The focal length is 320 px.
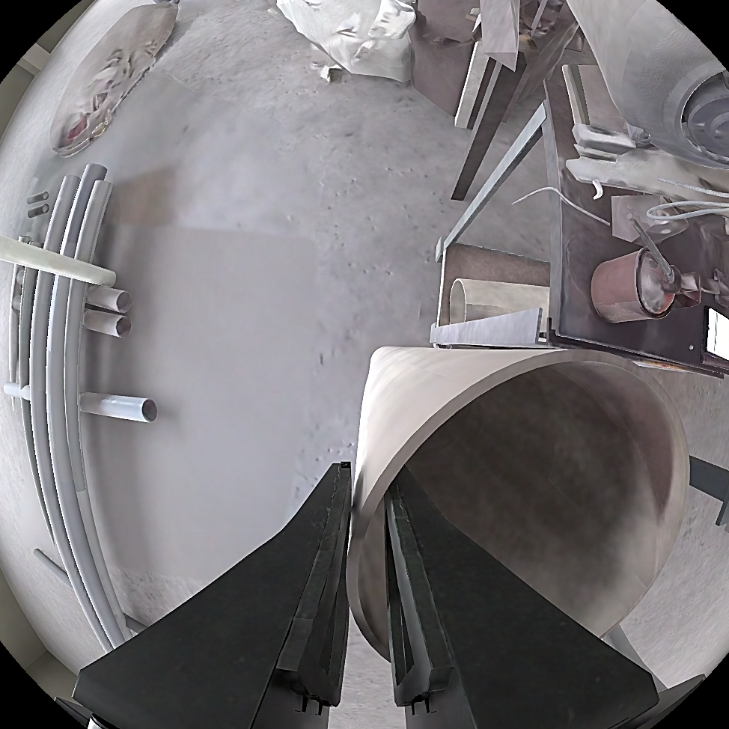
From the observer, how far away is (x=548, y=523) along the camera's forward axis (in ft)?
0.42

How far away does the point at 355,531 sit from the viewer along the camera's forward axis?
61mm

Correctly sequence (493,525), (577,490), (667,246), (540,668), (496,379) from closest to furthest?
(540,668) < (496,379) < (577,490) < (493,525) < (667,246)

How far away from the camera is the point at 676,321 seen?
0.29m

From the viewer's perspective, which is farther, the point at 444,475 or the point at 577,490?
the point at 444,475

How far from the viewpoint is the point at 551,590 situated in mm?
92

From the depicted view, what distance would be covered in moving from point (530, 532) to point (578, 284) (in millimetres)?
279

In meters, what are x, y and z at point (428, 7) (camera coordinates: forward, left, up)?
(0.604, -0.225, 1.293)

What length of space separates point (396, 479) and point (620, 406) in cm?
8.3

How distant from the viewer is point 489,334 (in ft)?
1.73

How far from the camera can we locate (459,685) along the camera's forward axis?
1.9 centimetres

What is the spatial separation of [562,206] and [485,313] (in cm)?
58.4

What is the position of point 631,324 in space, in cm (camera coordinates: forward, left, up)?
(29.2, -32.7, 4.9)

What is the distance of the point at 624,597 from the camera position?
0.06 m

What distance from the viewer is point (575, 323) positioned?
29.3 cm

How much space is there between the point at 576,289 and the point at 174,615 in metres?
0.39
